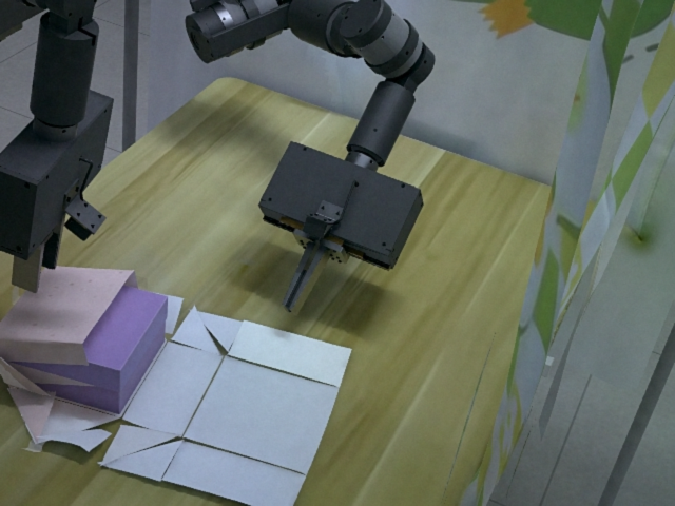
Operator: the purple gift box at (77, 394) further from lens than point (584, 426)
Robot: nope
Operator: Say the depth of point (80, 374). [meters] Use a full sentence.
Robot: From where the picture was taken, point (80, 374) is about 1.021 m away.
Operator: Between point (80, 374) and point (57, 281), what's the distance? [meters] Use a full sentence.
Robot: Measured in 3D, the distance from point (80, 374) to point (57, 281) is 0.114 m.
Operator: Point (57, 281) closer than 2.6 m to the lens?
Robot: yep
